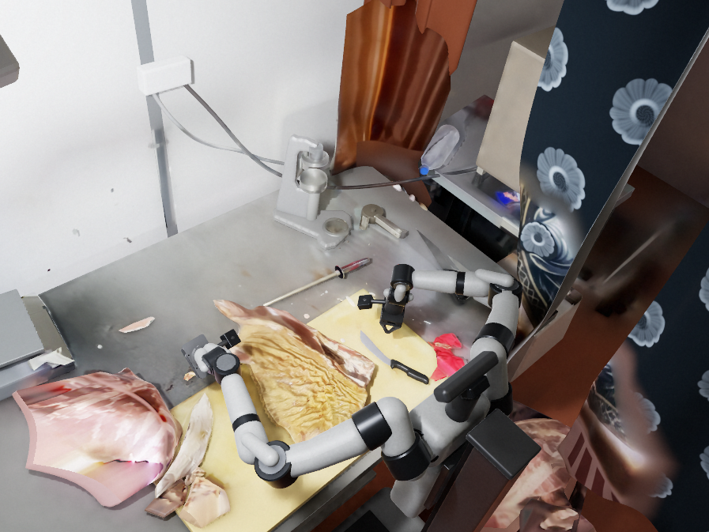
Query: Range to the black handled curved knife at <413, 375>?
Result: 193 centimeters
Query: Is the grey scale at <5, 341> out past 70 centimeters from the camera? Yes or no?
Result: Yes
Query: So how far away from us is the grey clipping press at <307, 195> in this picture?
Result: 231 centimeters
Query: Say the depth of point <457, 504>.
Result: 151 centimeters
